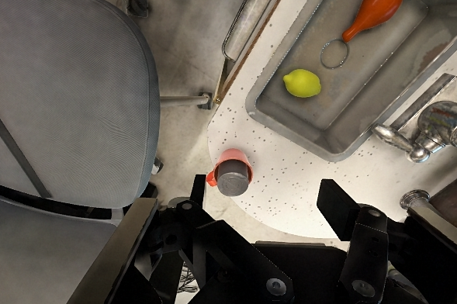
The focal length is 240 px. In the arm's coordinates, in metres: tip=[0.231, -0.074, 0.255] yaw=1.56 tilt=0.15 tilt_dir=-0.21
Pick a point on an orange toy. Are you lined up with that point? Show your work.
Orange toy: pixel (379, 1)
Spot straight below the gripper: (246, 101)
Offset right in the image ≈ 0.153 m
Offset up in the image ≈ 0.120 m
Image right, in the arm's axes = (cos(yaw), sin(yaw)) = (cos(1.56), sin(1.56)) = (0.011, 1.000)
Image up, in the arm's axes = (-sin(yaw), cos(yaw)) = (-1.000, 0.011)
Move = offset right · image right + offset up · image up = 0.153 · (0.011, 1.000) + 0.120 · (-1.000, 0.011) = (-0.118, 0.154) m
New position = tip + move = (0.231, -0.074) + (-0.118, 0.154) = (0.113, 0.080) m
Distance to move = √((-0.118)² + 0.154²) = 0.194 m
Lined up (within 0.02 m)? 0.194 ≥ 0.02, so no
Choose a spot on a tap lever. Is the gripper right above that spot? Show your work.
Tap lever: pixel (423, 154)
Spot straight below the gripper: (246, 101)
Offset right in the image ≈ 0.221 m
Offset up in the image ≈ -0.042 m
Image right, in the arm's axes = (cos(yaw), sin(yaw)) = (cos(1.56), sin(1.56)) = (0.011, 1.000)
Image up, in the arm's axes = (-sin(yaw), cos(yaw)) = (-1.000, 0.011)
Move = offset right · image right + offset up · image up = 0.221 · (0.011, 1.000) + (-0.042) · (-1.000, 0.011) = (0.044, 0.221) m
New position = tip + move = (0.231, -0.074) + (0.044, 0.221) = (0.275, 0.147) m
Distance to move = √(0.044² + 0.221²) = 0.225 m
Lined up (within 0.02 m)? 0.225 ≥ 0.02, so no
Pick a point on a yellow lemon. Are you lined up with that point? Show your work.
Yellow lemon: pixel (302, 78)
Spot straight below the gripper: (246, 101)
Offset right in the image ≈ 0.079 m
Offset up in the image ≈ 0.027 m
Image right, in the arm's axes = (cos(yaw), sin(yaw)) = (cos(1.56), sin(1.56)) = (0.011, 1.000)
Image up, in the arm's axes = (-sin(yaw), cos(yaw)) = (-1.000, 0.011)
Move = offset right · image right + offset up · image up = 0.079 · (0.011, 1.000) + 0.027 · (-1.000, 0.011) = (-0.026, 0.079) m
New position = tip + move = (0.231, -0.074) + (-0.026, 0.079) = (0.205, 0.005) m
Distance to move = √((-0.026)² + 0.079²) = 0.083 m
Lined up (within 0.02 m)? 0.083 ≥ 0.02, so no
